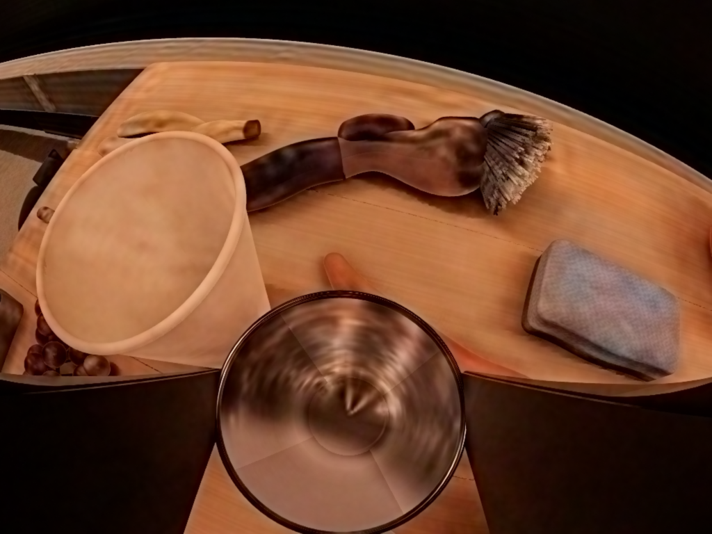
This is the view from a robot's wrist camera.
Query: What is the current distance between the fingertips and the sponge?
Result: 17.0 cm from the fingertips.
Query: How much approach distance remains between the fingertips and the white cup at 162,288?
Result: It's 8.5 cm.
Query: Tell me the sideways distance I'd have to cover to line up with the white cup at 162,288.
Result: My estimate is 10.3 cm left.
